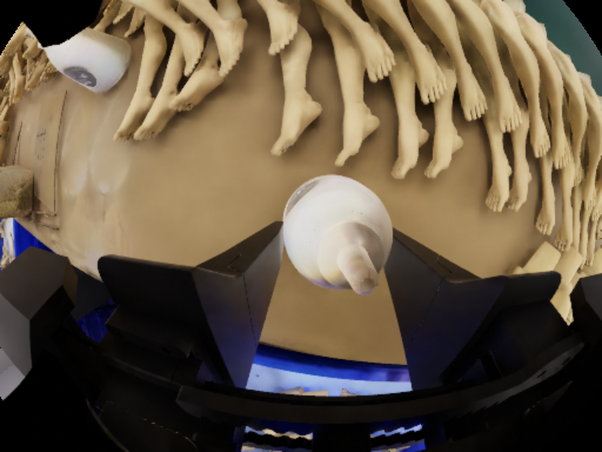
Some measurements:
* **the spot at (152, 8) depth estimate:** 0.086 m
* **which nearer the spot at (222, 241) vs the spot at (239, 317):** The spot at (239, 317)
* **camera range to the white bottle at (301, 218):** 0.073 m
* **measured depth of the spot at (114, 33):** 0.130 m
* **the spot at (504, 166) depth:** 0.119 m
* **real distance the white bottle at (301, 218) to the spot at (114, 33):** 0.275 m
